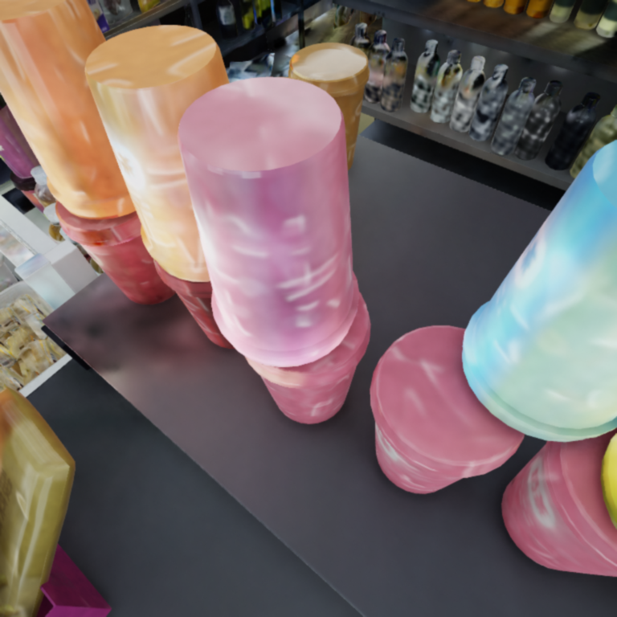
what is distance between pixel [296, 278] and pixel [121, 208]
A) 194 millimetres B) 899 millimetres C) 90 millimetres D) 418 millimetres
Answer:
A
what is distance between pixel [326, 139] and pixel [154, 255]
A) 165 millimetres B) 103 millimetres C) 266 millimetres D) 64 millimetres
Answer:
A
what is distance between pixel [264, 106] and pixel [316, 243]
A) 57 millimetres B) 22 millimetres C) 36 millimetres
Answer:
A
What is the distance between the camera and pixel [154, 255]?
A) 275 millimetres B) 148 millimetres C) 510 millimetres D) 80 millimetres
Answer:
A
